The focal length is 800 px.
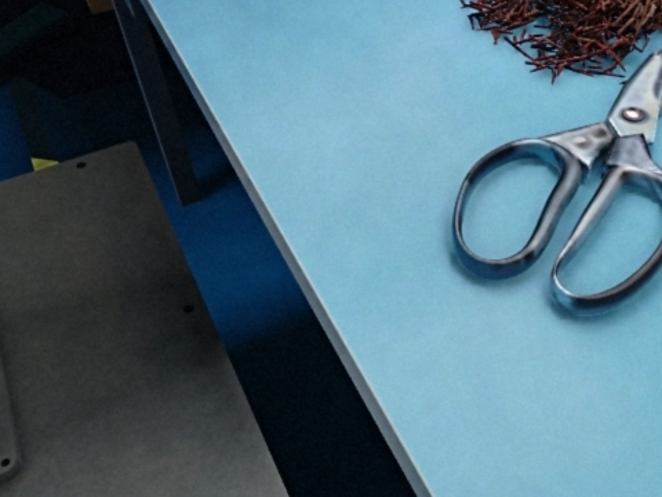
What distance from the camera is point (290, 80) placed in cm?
43.3

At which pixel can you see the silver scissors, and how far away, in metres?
(648, 93), 0.388 metres

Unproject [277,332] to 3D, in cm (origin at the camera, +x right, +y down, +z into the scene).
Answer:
(-7.7, 12.5, 124.4)

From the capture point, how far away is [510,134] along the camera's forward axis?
38.8cm

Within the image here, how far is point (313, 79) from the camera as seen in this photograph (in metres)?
0.432

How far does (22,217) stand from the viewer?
844 mm

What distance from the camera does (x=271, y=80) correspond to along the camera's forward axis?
435 millimetres

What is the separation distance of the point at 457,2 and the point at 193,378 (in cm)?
38.8

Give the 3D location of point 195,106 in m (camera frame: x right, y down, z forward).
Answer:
(-0.266, -0.284, 1.633)

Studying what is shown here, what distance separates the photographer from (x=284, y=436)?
1125 mm

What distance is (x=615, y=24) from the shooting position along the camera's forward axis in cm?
42.2

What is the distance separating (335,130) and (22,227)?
528 millimetres

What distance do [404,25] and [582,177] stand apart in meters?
0.156

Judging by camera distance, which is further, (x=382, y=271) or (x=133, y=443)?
(x=133, y=443)

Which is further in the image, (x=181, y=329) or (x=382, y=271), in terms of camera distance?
(x=181, y=329)

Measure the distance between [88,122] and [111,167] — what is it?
31.52 inches

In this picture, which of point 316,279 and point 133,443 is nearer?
point 316,279

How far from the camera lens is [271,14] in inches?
18.84
